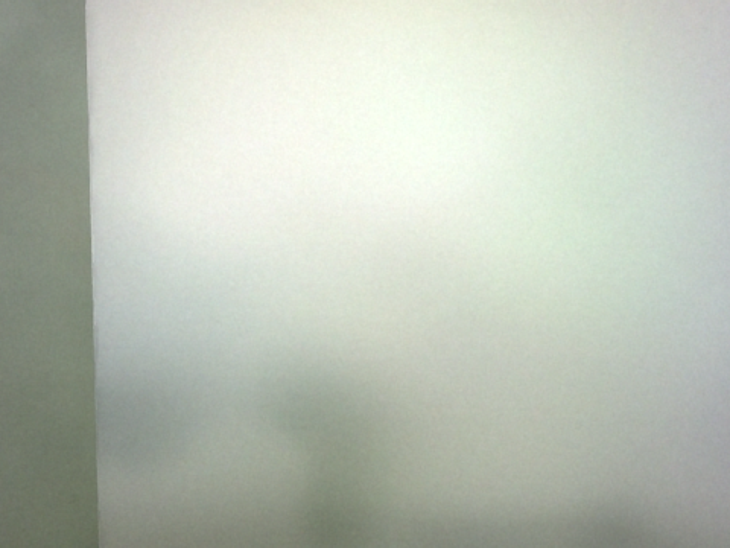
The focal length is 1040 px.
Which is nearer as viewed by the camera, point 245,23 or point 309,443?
point 245,23

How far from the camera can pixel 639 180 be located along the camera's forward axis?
1.355 metres

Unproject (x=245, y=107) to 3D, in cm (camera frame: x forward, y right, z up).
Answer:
(127.8, -14.6, 20.4)

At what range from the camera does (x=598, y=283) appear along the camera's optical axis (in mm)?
1370

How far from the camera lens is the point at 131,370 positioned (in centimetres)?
132.0

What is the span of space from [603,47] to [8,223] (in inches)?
64.62

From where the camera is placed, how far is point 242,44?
1.266 m

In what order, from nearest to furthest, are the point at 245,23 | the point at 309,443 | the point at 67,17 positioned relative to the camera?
the point at 245,23 < the point at 309,443 < the point at 67,17

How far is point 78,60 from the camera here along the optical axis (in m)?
2.446

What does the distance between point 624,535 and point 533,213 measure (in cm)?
47.3

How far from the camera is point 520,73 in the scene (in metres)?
1.309

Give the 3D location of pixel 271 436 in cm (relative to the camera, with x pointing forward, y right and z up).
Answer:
(135.1, -12.1, -21.0)

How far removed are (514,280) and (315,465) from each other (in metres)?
0.353

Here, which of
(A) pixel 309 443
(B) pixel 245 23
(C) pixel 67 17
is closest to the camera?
(B) pixel 245 23

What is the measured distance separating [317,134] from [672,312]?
529 millimetres

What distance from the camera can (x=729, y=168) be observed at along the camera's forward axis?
1372 mm

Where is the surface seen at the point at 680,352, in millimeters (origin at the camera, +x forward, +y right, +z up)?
(1404, 423, -105)

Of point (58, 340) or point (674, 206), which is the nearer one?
point (674, 206)

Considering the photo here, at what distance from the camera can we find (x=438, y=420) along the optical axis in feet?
4.501

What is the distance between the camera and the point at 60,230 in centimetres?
250.3

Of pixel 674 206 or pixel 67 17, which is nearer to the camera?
pixel 674 206

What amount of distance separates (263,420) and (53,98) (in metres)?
1.394

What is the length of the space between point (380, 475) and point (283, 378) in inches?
7.32
